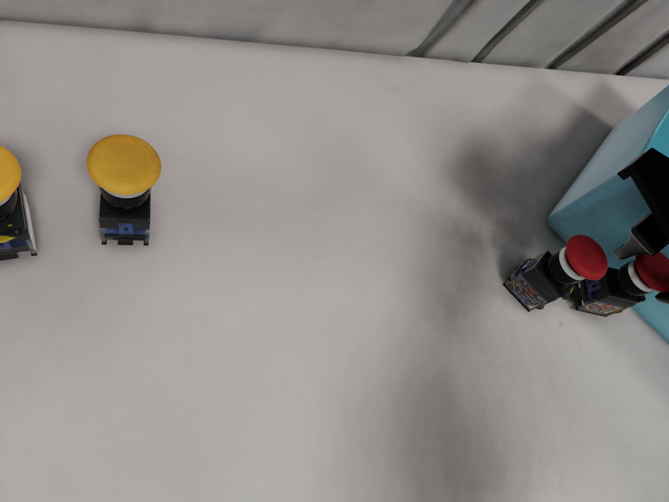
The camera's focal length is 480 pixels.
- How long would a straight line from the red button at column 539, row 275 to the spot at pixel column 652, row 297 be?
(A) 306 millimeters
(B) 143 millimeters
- B
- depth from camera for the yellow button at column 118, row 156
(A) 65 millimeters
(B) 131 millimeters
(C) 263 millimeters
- C
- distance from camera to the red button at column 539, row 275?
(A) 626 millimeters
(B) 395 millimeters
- B
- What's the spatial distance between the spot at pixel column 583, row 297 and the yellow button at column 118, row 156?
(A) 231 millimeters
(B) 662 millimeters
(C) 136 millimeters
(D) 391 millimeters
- D
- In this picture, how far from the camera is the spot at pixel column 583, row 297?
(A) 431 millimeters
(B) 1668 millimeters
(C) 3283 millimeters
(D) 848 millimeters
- A
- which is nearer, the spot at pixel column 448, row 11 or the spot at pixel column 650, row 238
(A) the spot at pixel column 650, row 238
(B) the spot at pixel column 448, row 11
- A
